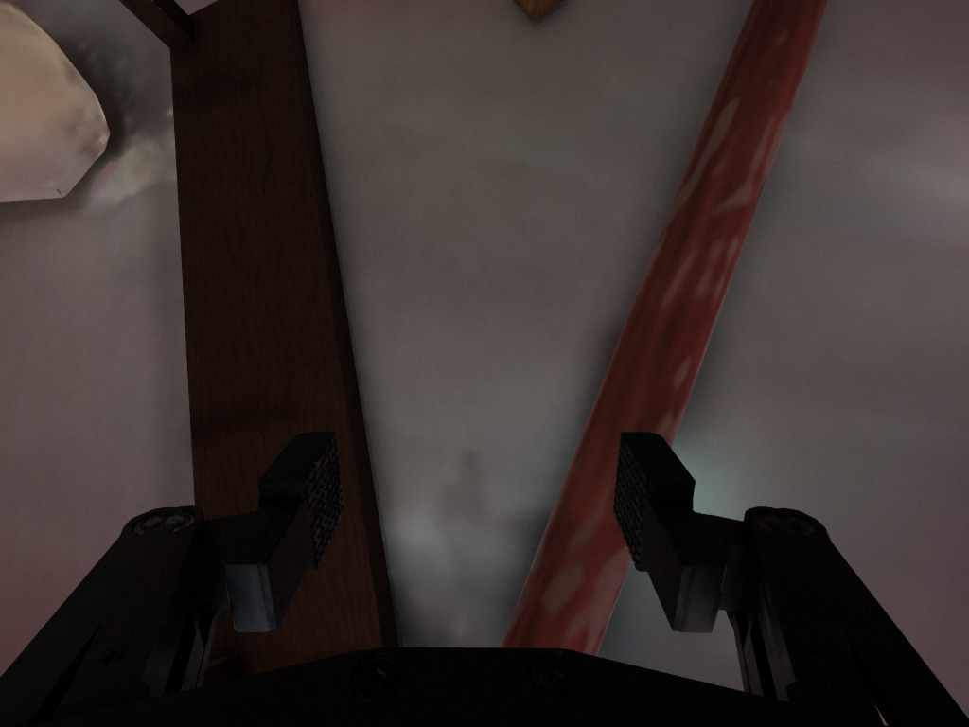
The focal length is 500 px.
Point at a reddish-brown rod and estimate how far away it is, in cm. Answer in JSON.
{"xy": [755, 98], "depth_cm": 19.7}
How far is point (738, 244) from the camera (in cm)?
19.4
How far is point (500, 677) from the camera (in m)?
0.045
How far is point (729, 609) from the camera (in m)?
0.075
